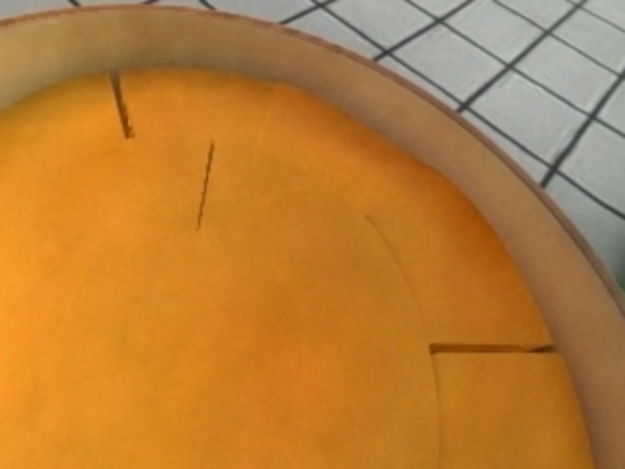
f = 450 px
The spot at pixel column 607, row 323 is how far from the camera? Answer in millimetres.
Approximately 74 mm
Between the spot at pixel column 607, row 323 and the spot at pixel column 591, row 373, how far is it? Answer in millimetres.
Approximately 7 mm
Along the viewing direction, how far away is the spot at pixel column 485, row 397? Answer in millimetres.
Approximately 73 mm
